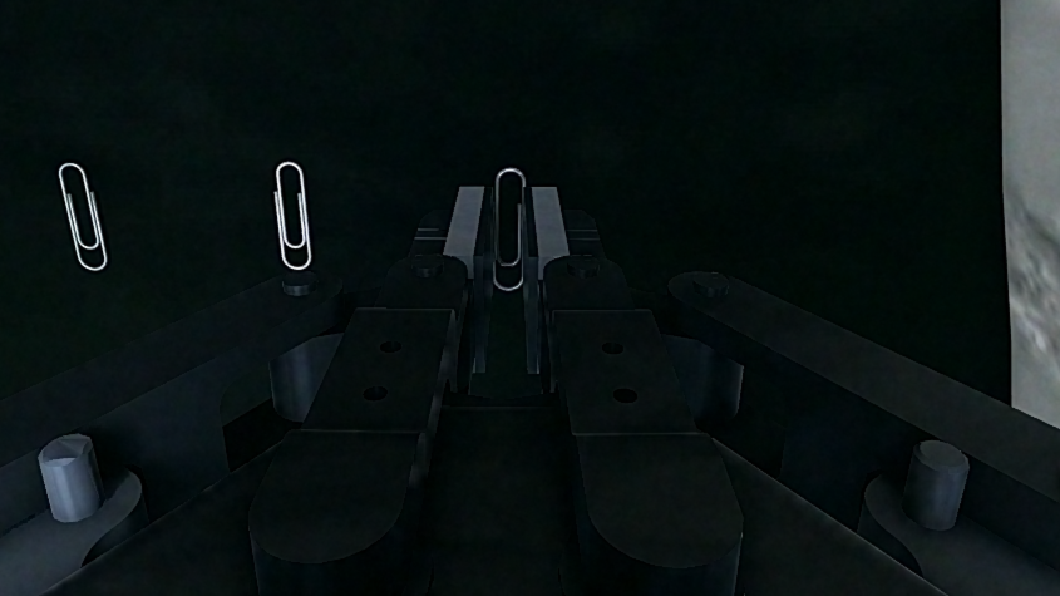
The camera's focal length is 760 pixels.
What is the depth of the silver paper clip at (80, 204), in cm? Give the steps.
True size: about 2.8 cm
Edges: (71, 162), (96, 270)
Size in pixels = sqrt((96 - 71)^2 + (270 - 162)^2) = 111 px
Depth = focal length * true size / size in pixels = 760 * 2.8 / 111 = 19.2 cm
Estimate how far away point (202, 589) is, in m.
0.06
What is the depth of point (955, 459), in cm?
7.6
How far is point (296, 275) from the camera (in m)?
0.11
